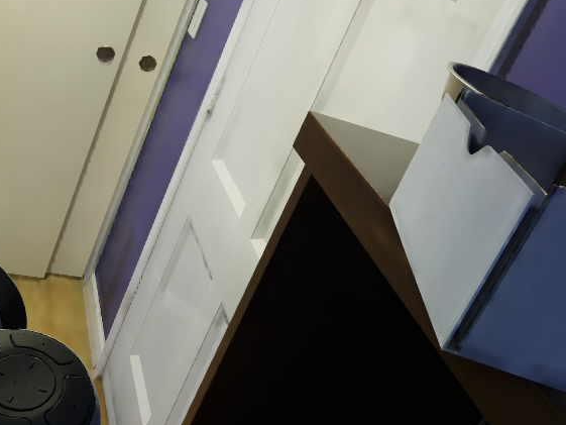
Which object, the open box at pixel 546,301 or the spot at 113,15, has more distance to the camera?
The spot at 113,15 is further away.

Compute the depth of the spot at 263,73 in camera coordinates.
1709 mm or so.

Depth order question: does the spot at 328,348 come after the spot at 204,24 going away from the camera? (yes/no)
No

How far into the scene is the spot at 202,13, counting from the camera?
Close to 2167 mm.

